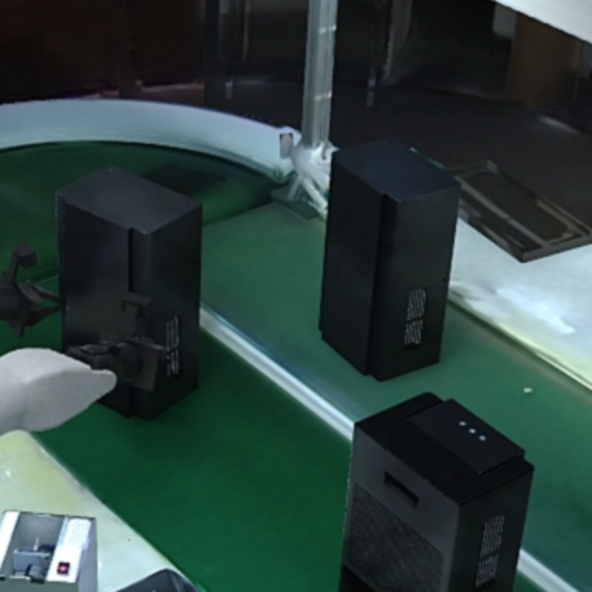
**which of the grey screw feeder @ (65, 569) and the spot at pixel (391, 394) does the camera see from farther away**
the spot at pixel (391, 394)

**Order the spot at pixel (260, 317) and the spot at pixel (249, 467) by distance to the camera: which is closest?**
the spot at pixel (249, 467)

**The black housing @ (362, 274) — depth in meters?**
2.53 metres

**Less than 2 metres between the lens and the spot at pixel (555, 425)?**
nope

**Compute the depth of the spot at pixel (435, 243) in camera coordinates. Give it in meters.**
2.50 metres

**Give me the range from the camera to the spot at pixel (237, 481). Give it in meters.**
2.35 metres

**From this vantage point, how far off is the spot at pixel (249, 543) in meters?**
2.23 metres

